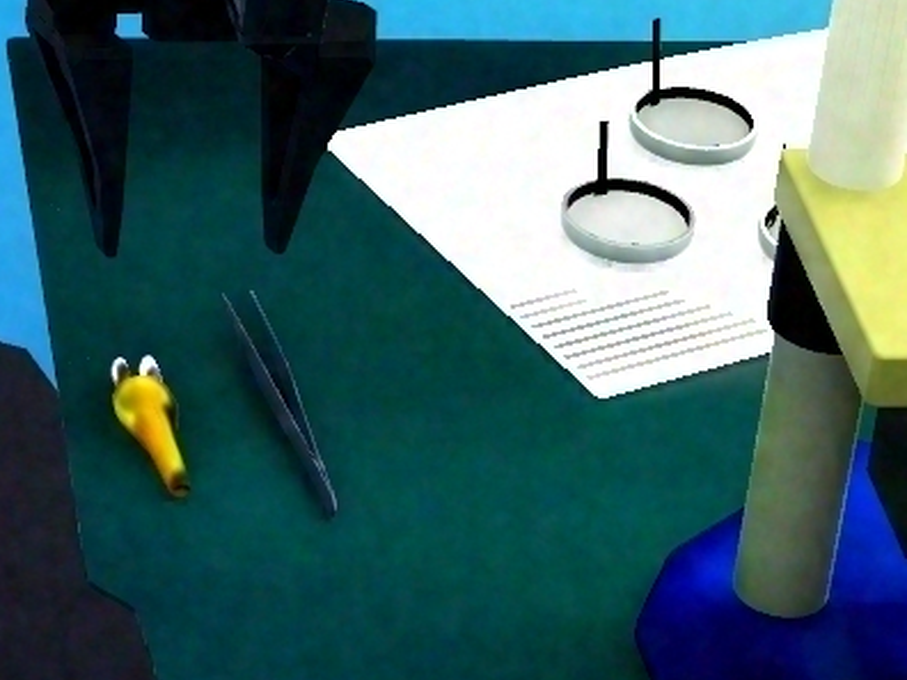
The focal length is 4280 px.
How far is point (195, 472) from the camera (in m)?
1.364
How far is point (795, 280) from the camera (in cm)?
125.0
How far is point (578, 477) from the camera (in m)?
1.381
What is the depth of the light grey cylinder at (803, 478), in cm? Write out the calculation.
True size ~ 2.9 cm
Opposite edges: (751, 470), (847, 486)
Apparent size = sqrt((847 - 751)**2 + (486 - 470)**2) = 97 px
Distance = focal length * true size / apparent size = 4280 * 2.9 / 97 = 128.0 cm
